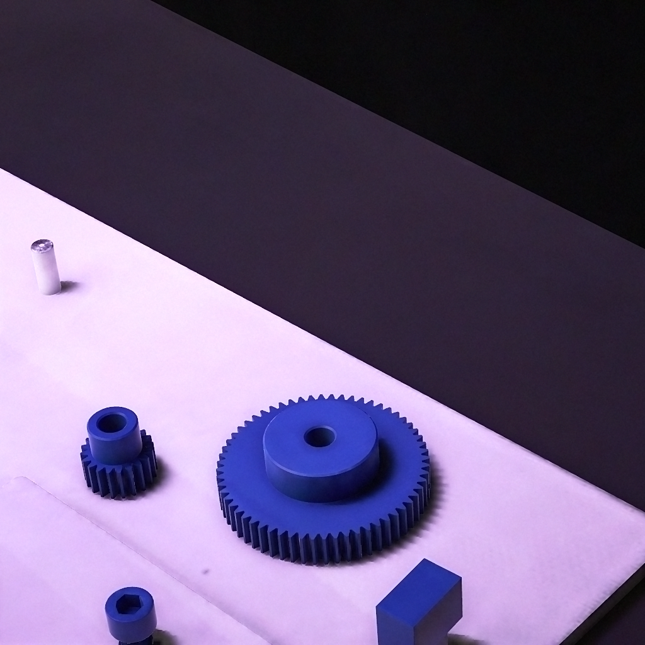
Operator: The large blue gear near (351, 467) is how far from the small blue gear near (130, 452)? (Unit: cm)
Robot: 6.8 cm.
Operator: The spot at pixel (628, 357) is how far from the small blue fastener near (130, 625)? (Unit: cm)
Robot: 20.4 cm.
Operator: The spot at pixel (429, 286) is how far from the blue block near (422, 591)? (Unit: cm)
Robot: 17.8 cm.
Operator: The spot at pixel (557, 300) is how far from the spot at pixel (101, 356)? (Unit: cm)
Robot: 15.4 cm.
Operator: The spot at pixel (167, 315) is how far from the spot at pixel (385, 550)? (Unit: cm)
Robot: 13.4 cm.
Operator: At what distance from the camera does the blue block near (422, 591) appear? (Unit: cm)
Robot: 46.3 cm.
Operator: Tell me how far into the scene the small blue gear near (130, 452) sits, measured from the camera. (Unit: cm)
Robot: 53.2 cm.
